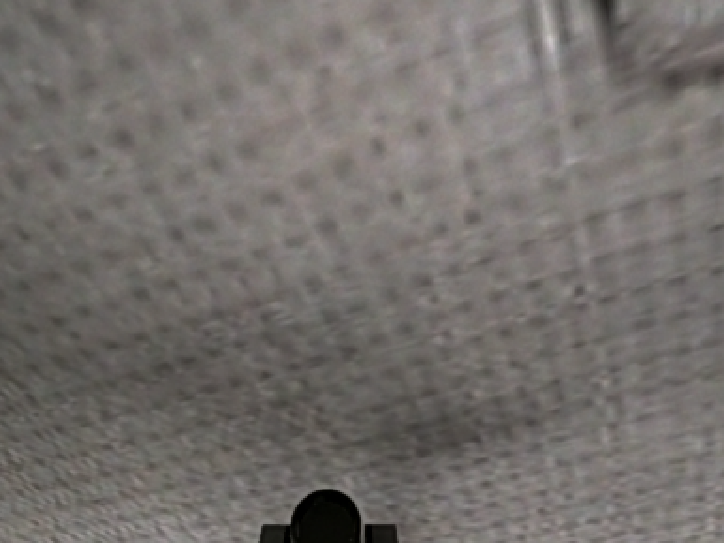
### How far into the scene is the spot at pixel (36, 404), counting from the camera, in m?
The depth is 0.137 metres.

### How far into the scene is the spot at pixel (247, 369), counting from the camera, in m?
The depth is 0.130 metres.

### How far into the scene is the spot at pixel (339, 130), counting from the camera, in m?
The depth is 0.092 metres.

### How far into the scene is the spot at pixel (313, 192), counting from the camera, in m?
The depth is 0.100 metres.

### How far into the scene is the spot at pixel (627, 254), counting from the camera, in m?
The depth is 0.110 metres.

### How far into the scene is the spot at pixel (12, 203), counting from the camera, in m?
The depth is 0.100 metres.

